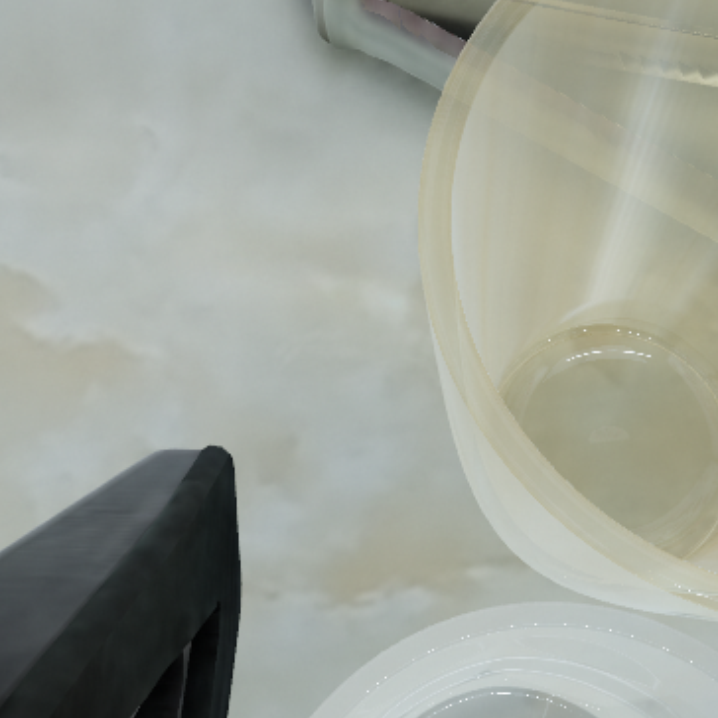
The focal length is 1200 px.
The spot at pixel (2, 324) — depth? (Unit: meters)
0.270 metres
I'd like the distance from the camera to the spot at pixel (314, 673). (Unit: meters)
0.248 metres
Where along the depth axis is the spot at pixel (123, 442), counting from the camera? (Unit: meters)
0.262 metres
